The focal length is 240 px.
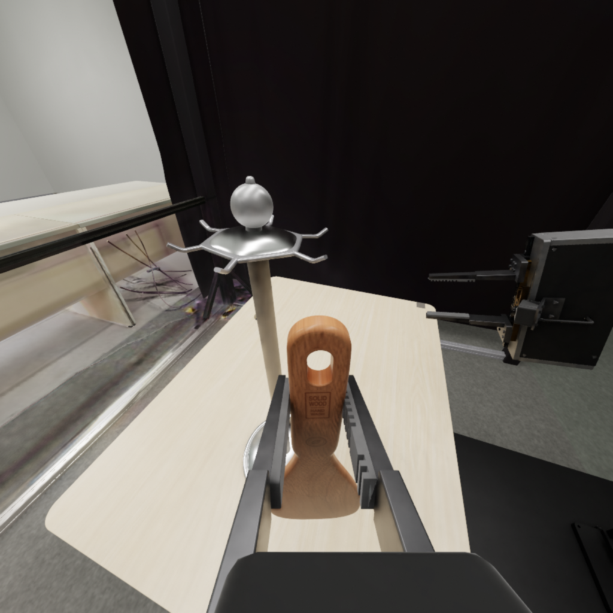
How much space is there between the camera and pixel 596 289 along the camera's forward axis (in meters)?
0.257

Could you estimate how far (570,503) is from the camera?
697mm

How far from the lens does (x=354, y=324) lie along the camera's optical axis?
719 millimetres

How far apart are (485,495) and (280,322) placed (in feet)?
2.634

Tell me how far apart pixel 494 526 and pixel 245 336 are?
0.867 meters

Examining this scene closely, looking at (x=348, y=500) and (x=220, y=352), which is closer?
(x=348, y=500)

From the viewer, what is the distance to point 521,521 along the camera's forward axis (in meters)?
0.664

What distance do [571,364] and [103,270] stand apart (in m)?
2.075

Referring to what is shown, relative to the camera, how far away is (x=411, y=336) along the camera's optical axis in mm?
676

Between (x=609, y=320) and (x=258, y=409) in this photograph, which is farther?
(x=258, y=409)

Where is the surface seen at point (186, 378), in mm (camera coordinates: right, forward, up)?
(-280, 555, -168)

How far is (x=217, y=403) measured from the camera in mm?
505

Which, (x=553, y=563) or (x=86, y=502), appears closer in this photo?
(x=86, y=502)

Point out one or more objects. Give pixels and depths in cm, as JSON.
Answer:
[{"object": "silver metal utensil stand", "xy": [265, 240], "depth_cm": 17.8}, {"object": "brown wooden spatula", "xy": [336, 493], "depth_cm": 17.3}]

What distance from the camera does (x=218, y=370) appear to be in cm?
57.5

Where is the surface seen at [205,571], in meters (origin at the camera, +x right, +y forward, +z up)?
(-0.132, 0.311, -0.346)

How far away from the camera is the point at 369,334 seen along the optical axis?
681 millimetres

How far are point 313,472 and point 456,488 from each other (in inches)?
15.15
